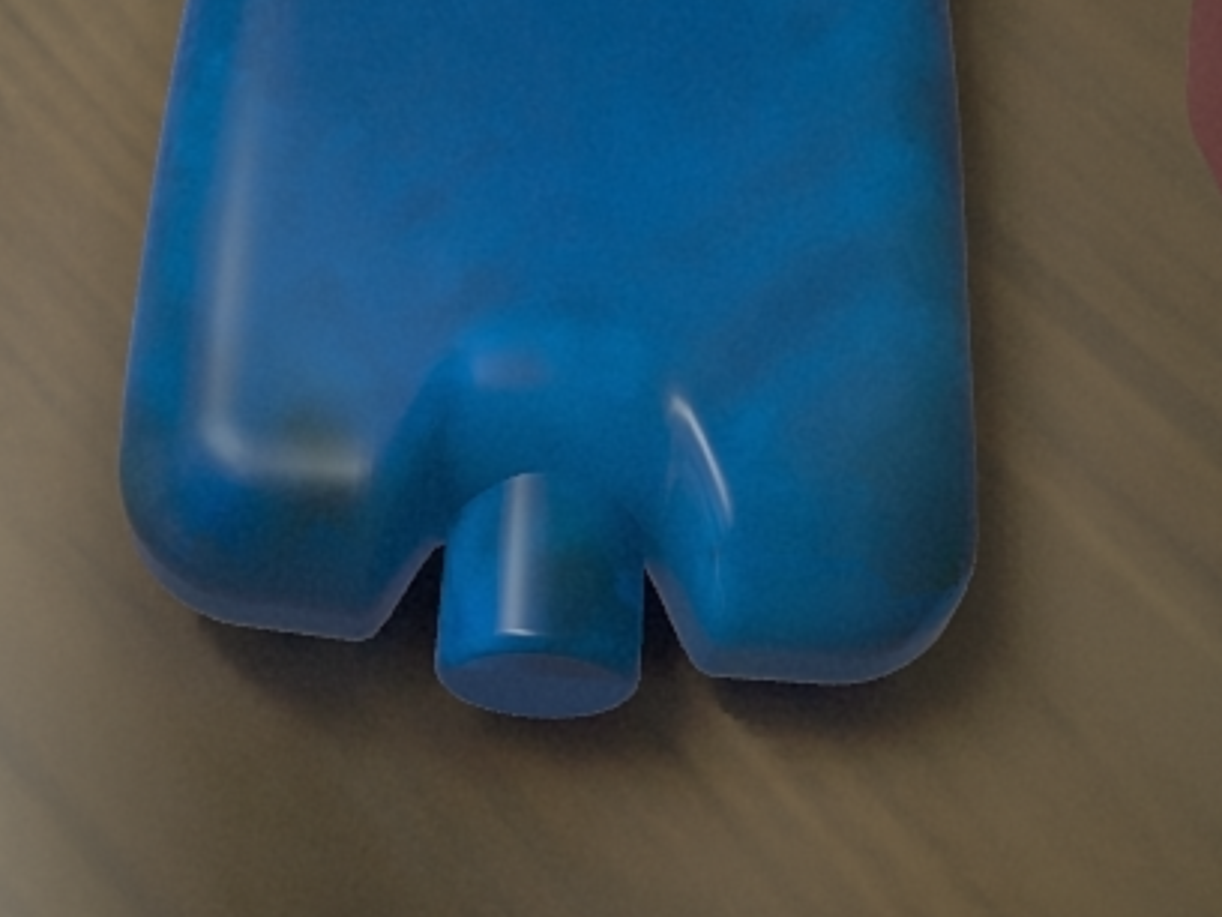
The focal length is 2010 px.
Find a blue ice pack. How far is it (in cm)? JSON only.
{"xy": [432, 58], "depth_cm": 21.6}
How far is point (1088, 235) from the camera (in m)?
0.244
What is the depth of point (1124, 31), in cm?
26.0
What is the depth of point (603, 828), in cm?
20.4
